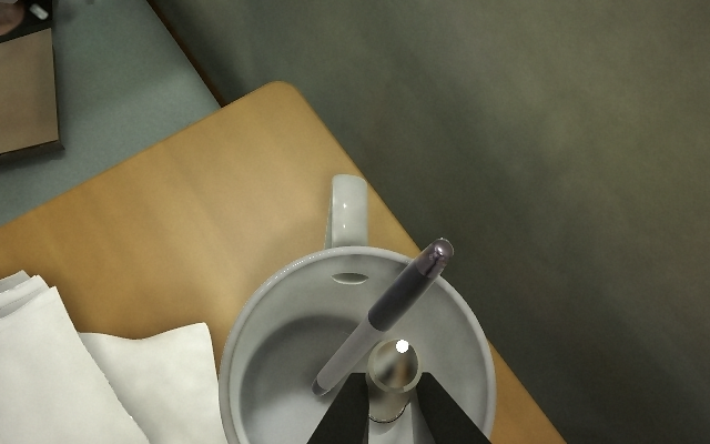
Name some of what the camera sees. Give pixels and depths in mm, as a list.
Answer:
- pen (356, 343): 242 mm

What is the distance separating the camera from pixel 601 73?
0.304m

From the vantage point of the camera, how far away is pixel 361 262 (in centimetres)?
21.7

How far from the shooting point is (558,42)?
0.317m

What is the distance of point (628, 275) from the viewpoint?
1.189 feet

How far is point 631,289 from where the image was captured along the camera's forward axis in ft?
1.200

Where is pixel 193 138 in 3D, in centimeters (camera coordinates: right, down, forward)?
(-9.0, -4.7, 34.2)

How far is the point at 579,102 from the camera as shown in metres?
0.326

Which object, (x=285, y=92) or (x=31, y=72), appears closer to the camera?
(x=285, y=92)

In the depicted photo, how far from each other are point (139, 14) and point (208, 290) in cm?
49.7

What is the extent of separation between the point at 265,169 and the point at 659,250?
0.221 meters

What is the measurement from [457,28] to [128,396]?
10.90 inches

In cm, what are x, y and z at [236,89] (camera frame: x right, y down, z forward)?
(-14.8, -16.6, 76.6)

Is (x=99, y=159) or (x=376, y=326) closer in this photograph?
(x=376, y=326)

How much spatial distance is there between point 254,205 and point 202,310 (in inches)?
2.47

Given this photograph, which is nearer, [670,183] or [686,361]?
[670,183]

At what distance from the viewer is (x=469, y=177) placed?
1.461 feet

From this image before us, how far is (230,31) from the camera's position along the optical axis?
68.4 centimetres
